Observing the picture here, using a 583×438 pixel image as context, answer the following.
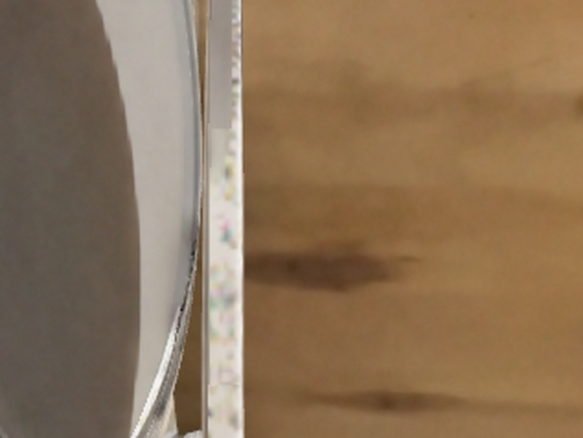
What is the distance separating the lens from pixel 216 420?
0.485 ft

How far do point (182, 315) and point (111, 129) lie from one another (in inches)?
4.87

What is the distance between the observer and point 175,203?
46.9cm

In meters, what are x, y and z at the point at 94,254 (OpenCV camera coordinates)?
(-0.074, 0.013, 0.360)

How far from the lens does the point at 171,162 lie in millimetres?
462

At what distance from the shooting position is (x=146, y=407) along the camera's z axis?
42.4 centimetres

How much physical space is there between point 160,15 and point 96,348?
164mm

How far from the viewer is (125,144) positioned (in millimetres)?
395

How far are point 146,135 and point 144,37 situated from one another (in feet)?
0.137

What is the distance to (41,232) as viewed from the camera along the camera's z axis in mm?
312

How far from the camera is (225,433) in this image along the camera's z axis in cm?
14.8

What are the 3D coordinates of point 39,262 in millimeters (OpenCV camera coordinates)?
(-82, 14, 311)

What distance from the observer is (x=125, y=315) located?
0.397m

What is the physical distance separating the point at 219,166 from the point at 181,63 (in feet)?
1.078

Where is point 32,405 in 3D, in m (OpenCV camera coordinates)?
(-0.084, 0.060, 0.305)

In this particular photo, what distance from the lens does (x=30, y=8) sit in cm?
30.4

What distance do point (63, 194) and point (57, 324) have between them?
4.5 cm

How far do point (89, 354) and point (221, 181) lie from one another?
0.714ft
